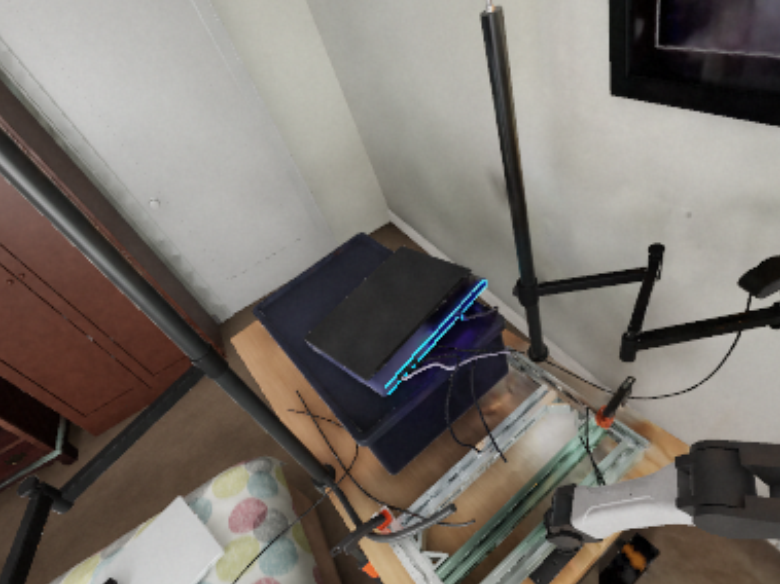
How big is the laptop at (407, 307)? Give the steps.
Physical span ≈ 36.4 cm
Endpoints: (342, 369), (455, 263)
Span in the image = √((455 − 342)² + (369 − 263)²) = 155 px
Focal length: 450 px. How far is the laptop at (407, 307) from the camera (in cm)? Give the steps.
Depth = focal length × physical span ÷ span in the image = 450 × 36.4 ÷ 155 = 105.7 cm
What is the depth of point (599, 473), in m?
0.832
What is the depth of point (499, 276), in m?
2.089
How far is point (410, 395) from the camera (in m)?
0.877
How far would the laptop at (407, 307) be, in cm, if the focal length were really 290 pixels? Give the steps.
Depth = focal length × physical span ÷ span in the image = 290 × 36.4 ÷ 155 = 68.1 cm
